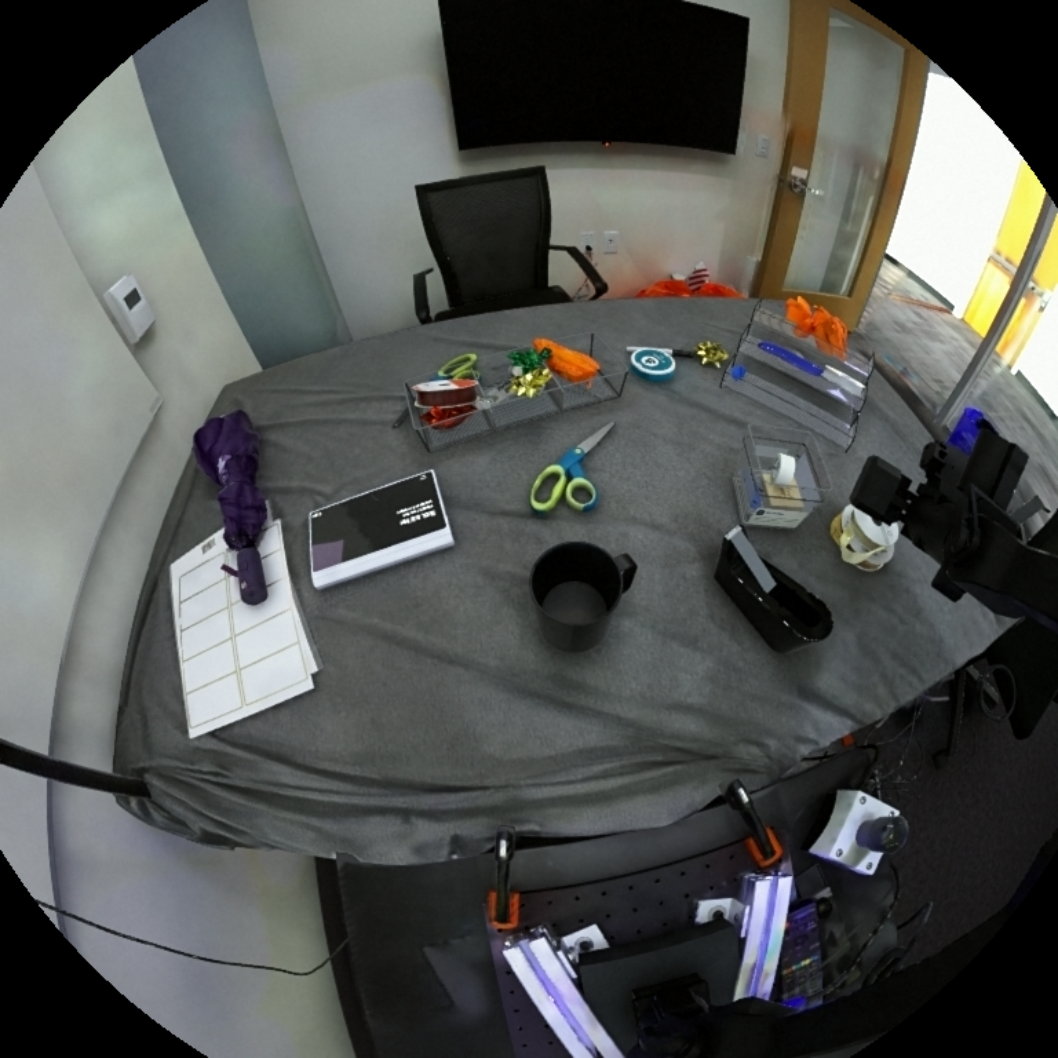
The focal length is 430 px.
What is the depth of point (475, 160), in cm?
132.7
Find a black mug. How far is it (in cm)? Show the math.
Location: (558, 586)
Edge pixels: (548, 643), (597, 545)
Span in pixels = √((597 - 548)² + (643 - 545)²) = 110 px
Physical span ≈ 10.9 cm
Distance from the camera = focal length · physical span / span in pixels = 430 · 10.9 / 110 = 42.6 cm
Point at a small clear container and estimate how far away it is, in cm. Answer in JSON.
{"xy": [774, 442], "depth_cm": 48.5}
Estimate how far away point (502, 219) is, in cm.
119.7
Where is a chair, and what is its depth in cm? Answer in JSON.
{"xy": [489, 261], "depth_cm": 131.2}
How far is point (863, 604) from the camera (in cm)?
43.1
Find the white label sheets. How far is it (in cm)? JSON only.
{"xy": [261, 641], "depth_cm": 45.9}
